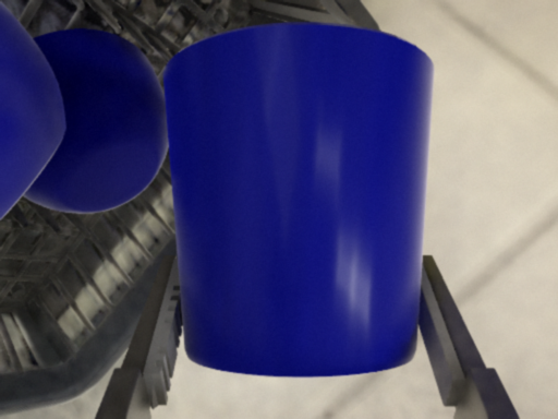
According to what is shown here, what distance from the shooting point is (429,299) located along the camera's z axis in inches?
5.41

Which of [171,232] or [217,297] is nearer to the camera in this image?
[217,297]

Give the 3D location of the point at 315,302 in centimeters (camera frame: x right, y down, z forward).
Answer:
(0.8, 2.1, 11.4)

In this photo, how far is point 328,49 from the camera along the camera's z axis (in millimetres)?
115

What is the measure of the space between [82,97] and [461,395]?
8.08 inches

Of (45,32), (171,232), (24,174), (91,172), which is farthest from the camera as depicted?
(171,232)

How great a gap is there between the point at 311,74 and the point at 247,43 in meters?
0.02

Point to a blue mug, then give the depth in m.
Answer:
(330, 131), 0.115 m

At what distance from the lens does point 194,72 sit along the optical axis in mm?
125

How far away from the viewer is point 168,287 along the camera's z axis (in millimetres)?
141

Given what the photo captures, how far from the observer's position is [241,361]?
0.386 ft

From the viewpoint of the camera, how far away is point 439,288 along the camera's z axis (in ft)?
0.46

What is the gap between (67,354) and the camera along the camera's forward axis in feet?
1.22

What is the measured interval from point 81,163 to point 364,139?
0.568 feet

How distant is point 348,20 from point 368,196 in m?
0.17

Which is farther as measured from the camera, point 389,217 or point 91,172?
point 91,172

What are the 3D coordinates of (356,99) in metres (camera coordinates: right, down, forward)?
(0.018, -0.025, 0.116)

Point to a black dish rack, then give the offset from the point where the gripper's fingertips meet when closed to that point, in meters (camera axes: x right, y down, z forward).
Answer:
(60,359), offset (-0.170, 0.093, 0.220)

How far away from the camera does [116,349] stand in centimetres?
34.9
